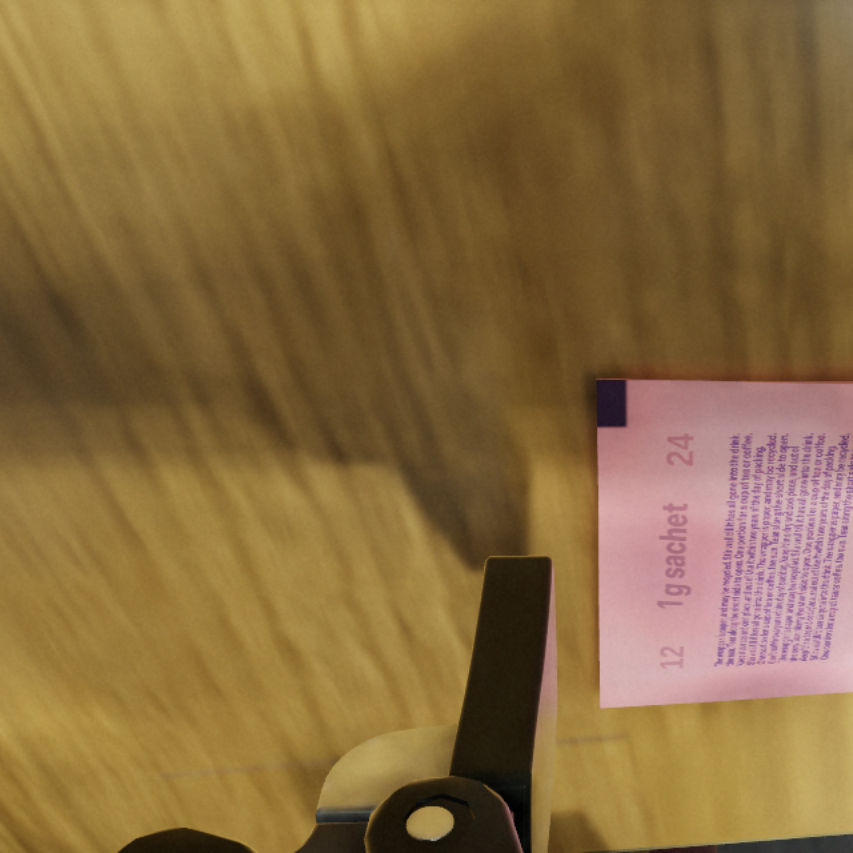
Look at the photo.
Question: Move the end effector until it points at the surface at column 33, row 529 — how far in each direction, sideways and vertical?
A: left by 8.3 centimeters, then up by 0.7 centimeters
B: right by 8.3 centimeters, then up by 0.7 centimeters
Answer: A

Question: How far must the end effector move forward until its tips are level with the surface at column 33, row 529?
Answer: 0.8 centimeters

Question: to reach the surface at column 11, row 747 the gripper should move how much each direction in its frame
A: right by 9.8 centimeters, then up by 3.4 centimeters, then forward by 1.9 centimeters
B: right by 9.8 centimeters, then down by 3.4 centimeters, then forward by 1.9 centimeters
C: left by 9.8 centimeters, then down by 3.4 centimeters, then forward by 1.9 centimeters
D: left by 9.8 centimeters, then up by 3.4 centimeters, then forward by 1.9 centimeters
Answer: C

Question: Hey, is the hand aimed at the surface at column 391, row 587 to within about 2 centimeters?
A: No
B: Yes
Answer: A

